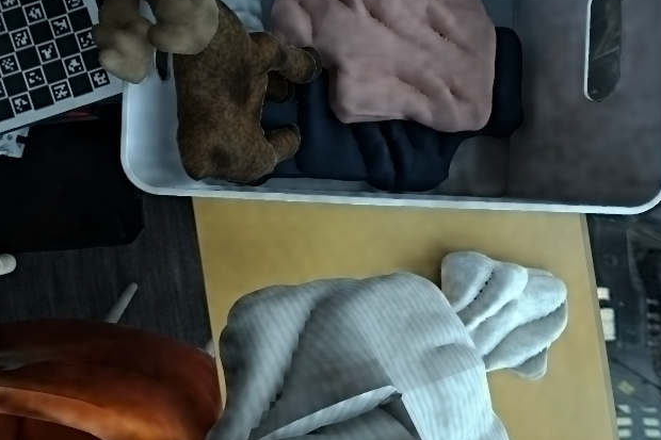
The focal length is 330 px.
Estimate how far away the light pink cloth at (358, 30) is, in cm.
33.1
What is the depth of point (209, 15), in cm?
19.2
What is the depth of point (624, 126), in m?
0.253
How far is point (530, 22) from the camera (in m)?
0.355
